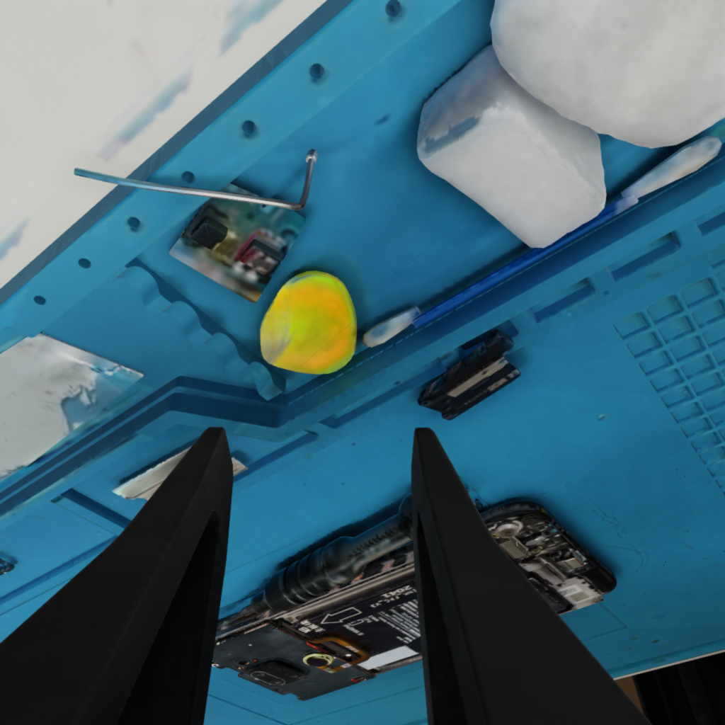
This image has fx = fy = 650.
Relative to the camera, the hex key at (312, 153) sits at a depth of 4.8 inches.
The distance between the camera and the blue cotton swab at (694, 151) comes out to 4.6 inches.
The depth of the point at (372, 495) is 7.9 inches.
